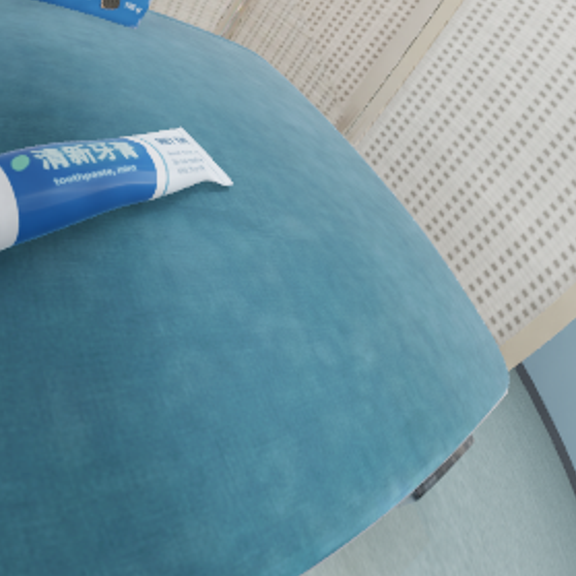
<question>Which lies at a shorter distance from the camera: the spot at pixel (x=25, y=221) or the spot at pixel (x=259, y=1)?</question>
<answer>the spot at pixel (x=25, y=221)</answer>
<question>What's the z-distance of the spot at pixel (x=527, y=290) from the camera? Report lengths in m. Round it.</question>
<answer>about 0.51 m</answer>
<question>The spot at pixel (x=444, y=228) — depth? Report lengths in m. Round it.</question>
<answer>about 0.60 m</answer>
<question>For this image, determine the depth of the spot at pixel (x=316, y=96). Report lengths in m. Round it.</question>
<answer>about 0.75 m</answer>
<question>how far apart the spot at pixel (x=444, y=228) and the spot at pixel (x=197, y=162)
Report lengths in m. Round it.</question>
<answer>about 0.48 m</answer>
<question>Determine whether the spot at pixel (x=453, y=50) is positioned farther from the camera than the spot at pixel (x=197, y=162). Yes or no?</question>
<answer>yes</answer>
